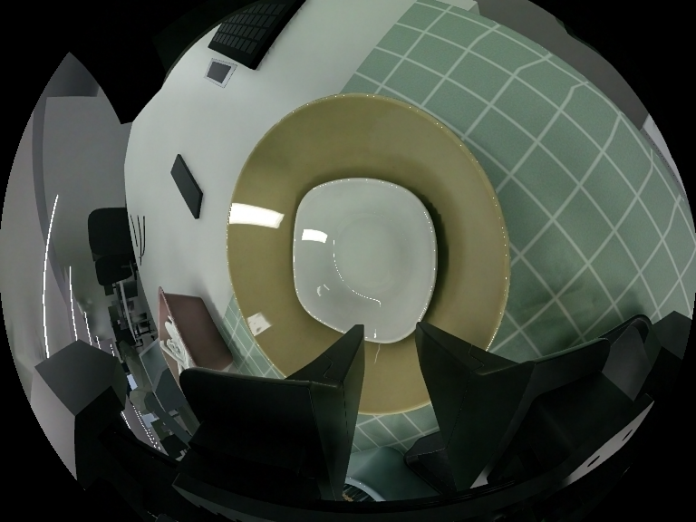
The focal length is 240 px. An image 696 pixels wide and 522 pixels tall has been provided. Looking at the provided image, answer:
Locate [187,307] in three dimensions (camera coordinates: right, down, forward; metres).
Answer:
(-0.320, 0.093, 0.399)

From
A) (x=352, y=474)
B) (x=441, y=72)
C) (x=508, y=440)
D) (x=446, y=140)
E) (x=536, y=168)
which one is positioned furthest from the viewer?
(x=352, y=474)

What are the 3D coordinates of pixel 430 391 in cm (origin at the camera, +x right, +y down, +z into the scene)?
(3.2, 5.0, 7.8)

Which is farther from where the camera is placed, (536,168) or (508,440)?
(536,168)

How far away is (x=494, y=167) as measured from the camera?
152mm

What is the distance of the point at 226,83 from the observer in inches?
12.67

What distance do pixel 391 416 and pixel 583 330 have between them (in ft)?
0.722

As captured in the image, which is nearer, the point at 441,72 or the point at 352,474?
the point at 441,72

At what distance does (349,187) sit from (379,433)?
11.32 inches

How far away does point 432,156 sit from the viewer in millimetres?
120

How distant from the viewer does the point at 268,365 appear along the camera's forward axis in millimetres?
347

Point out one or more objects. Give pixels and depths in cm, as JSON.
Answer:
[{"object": "white square bowl", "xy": [338, 277], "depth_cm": 22.1}, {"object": "dark grey rectangular slab", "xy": [179, 172], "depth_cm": 43.5}]

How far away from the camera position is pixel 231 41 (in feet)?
0.939

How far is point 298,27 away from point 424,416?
0.524 m

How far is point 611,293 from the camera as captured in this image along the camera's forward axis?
0.352ft

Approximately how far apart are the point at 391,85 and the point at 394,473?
408 mm

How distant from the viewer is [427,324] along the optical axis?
0.313ft

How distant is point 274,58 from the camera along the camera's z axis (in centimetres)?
25.4
